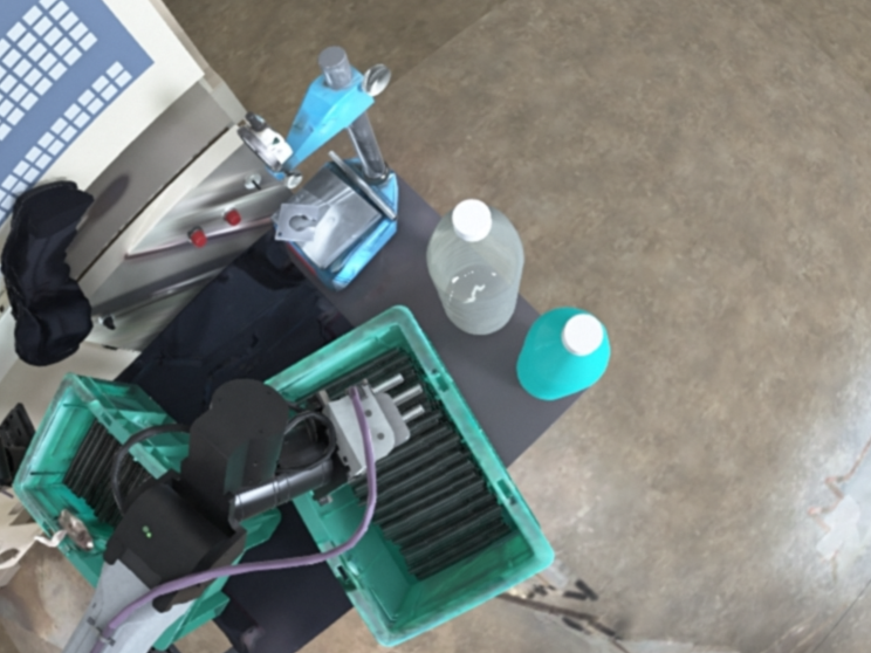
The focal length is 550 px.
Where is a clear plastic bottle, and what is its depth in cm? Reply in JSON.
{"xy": [478, 291], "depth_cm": 49.7}
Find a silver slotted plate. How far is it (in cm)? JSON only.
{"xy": [308, 211], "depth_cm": 69.4}
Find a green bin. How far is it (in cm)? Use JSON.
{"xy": [60, 449], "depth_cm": 58.9}
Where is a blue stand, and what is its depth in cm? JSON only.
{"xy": [316, 121], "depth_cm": 51.8}
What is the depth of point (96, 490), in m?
0.623
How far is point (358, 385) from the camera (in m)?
0.405
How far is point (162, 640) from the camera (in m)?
0.486
